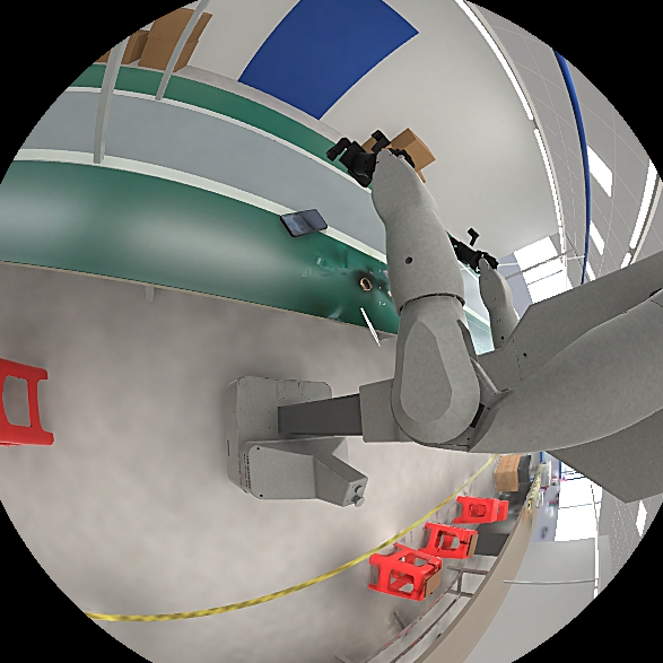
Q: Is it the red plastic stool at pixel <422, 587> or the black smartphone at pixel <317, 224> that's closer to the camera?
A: the black smartphone
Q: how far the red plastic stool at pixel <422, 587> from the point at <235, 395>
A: 1674 mm
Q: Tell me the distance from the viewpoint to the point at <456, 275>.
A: 287 mm
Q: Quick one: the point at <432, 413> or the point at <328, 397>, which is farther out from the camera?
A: the point at <328, 397>
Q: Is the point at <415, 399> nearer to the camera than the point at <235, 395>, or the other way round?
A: the point at <415, 399>
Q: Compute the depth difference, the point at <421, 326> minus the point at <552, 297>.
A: -58 mm
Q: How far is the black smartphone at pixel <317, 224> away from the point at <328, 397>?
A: 828 mm
